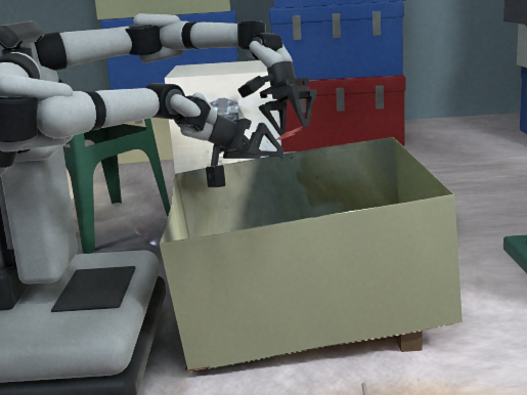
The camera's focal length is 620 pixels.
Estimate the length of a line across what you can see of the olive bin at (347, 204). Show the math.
True span ~ 64.4 cm
Edge pixels: (166, 275), (456, 223)
Apparent span = sqrt((456 - 166)**2 + (275 - 223)**2) = 295 px
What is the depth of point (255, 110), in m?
1.88
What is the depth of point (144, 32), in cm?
146.1
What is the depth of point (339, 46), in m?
3.16
